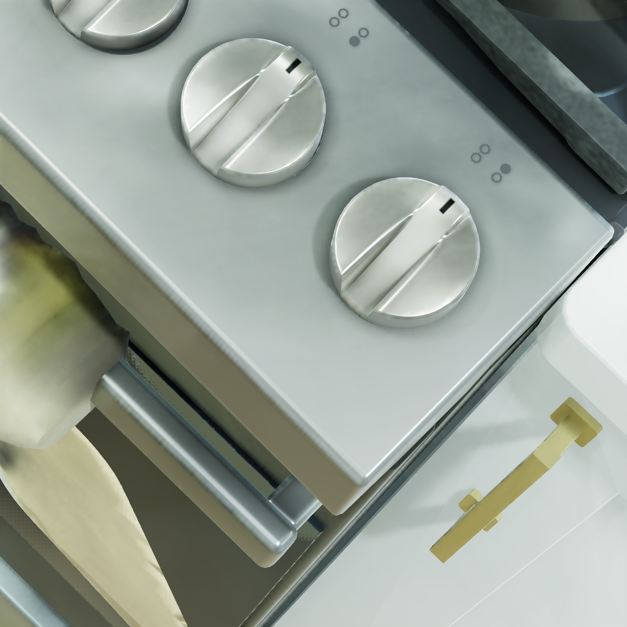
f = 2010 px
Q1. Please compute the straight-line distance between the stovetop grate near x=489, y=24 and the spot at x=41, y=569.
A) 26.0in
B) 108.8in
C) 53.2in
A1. A

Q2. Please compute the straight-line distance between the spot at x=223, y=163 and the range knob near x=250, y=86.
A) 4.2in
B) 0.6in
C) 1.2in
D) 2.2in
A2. C

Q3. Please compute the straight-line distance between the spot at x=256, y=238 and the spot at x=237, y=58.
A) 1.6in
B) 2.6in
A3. B

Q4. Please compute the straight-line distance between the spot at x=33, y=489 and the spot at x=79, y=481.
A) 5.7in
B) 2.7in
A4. B

